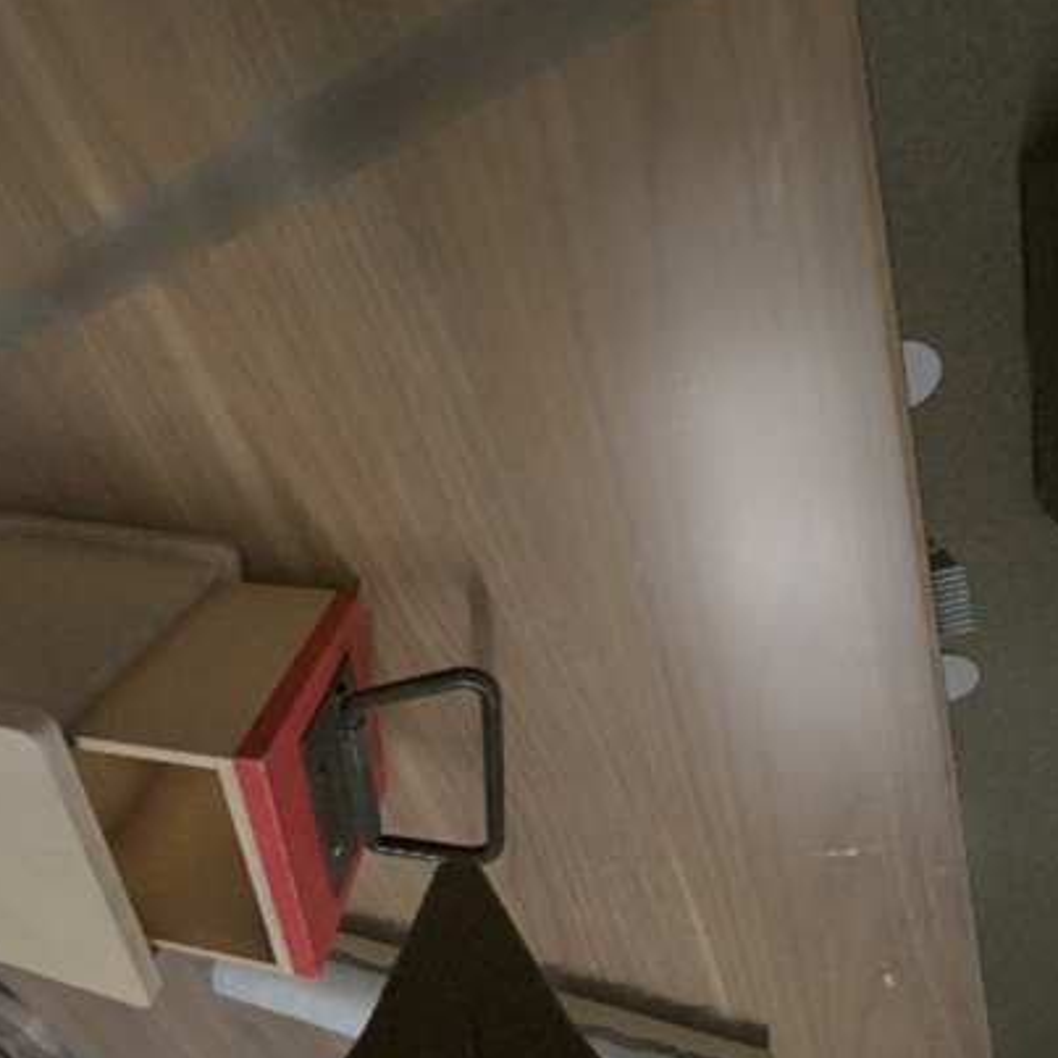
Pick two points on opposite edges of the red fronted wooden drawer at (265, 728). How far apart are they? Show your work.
Actual span ~ 12.7 cm
Opposite edges: (185, 609), (359, 868)
Apparent span = sqrt((359 - 185)**2 + (868 - 609)**2) = 312 px
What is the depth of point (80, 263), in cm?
23.6
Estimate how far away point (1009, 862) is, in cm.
129.4
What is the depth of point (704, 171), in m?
0.175
